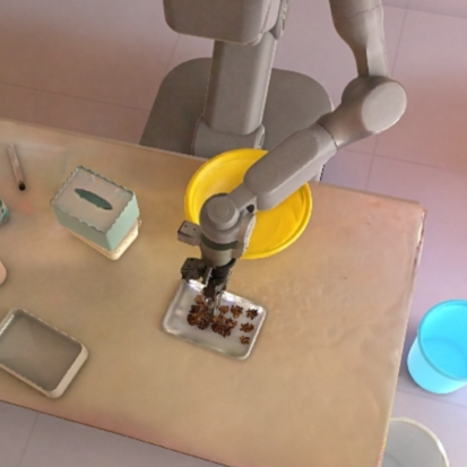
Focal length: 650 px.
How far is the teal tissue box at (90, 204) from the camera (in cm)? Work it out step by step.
Actual span ~ 18.5 cm
Edges: (59, 188), (131, 226)
Span in the image = sqrt((131 - 59)**2 + (226 - 188)**2) = 81 px
Distance from the camera = focal length * actual span / span in the image = 650 * 18.5 / 81 = 148.5 cm
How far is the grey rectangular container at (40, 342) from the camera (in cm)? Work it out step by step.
Actual span ~ 14.6 cm
Edges: (19, 378), (51, 325)
Span in the image = sqrt((51 - 19)**2 + (378 - 325)**2) = 62 px
Distance from the camera = focal length * actual span / span in the image = 650 * 14.6 / 62 = 153.1 cm
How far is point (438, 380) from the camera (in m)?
1.823
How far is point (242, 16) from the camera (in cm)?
129.9
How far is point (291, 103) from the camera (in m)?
2.027
